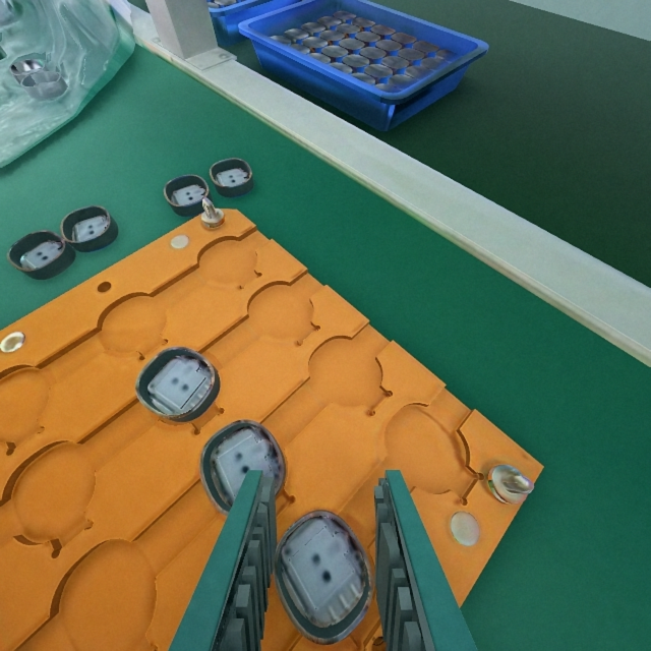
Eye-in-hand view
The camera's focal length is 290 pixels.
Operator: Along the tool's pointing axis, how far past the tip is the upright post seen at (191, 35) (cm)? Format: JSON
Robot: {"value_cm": 23.1}
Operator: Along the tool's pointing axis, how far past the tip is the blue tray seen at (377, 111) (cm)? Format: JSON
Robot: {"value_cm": 24.3}
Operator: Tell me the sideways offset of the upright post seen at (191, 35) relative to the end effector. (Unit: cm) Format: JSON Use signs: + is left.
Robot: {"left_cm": 11.4}
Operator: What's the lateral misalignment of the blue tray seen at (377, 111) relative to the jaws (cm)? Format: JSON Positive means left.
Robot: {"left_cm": -5.0}
